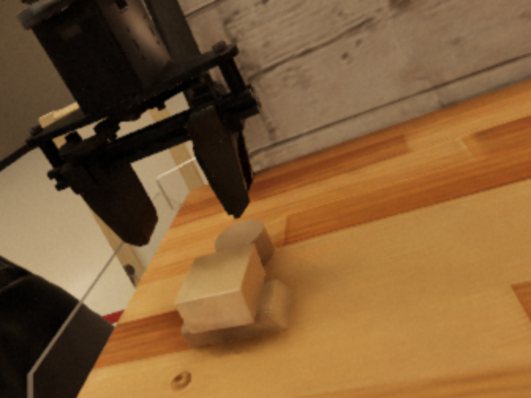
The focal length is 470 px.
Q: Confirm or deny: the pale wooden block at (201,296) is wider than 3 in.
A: Nope
